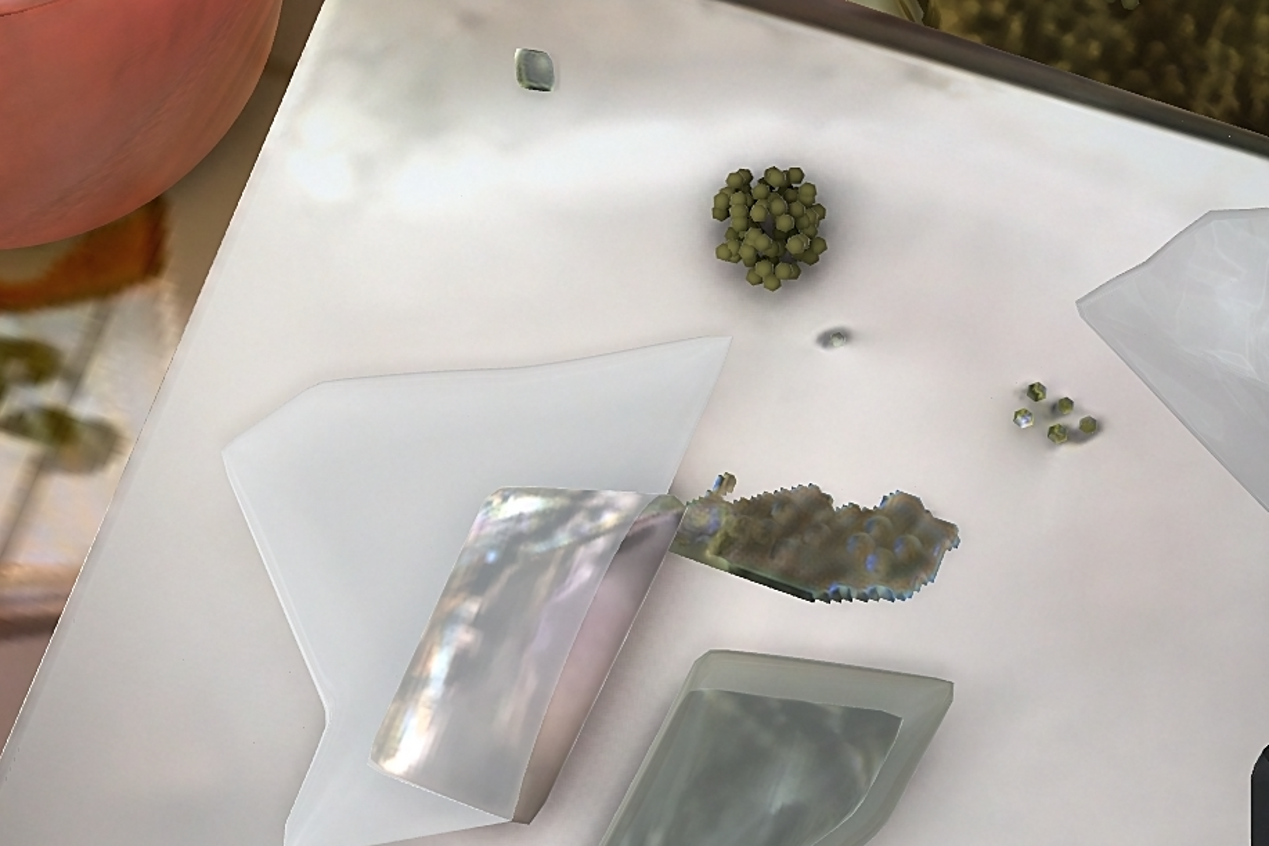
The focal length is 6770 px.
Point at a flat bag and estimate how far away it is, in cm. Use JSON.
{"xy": [473, 555], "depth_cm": 166.0}
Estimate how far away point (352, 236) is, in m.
1.722
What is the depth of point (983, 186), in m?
1.721
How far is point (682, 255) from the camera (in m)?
1.717
